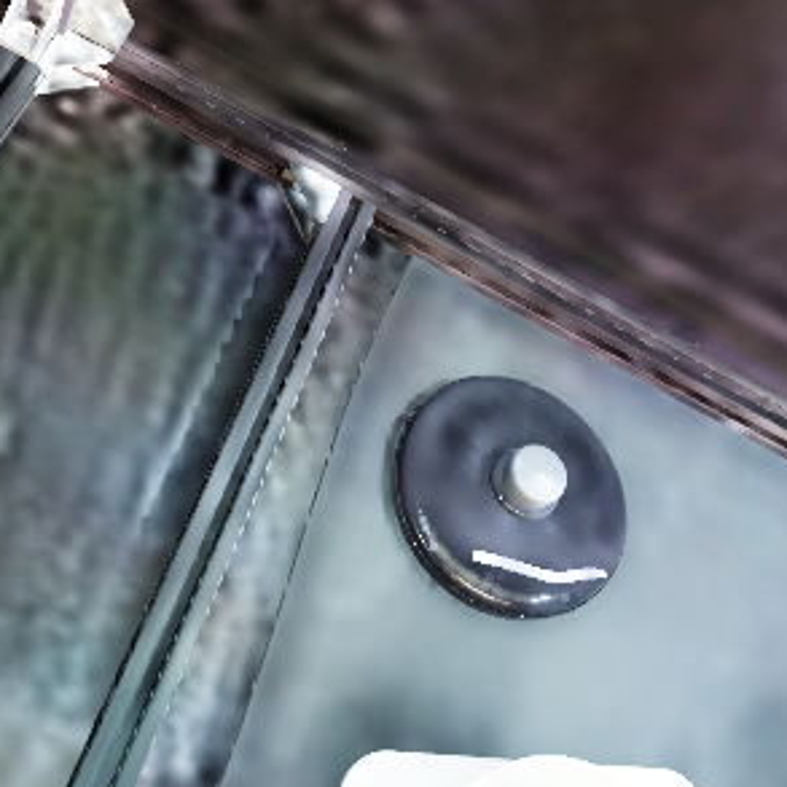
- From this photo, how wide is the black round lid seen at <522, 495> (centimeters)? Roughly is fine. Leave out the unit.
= 11
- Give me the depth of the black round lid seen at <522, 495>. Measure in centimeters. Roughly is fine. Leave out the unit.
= 54
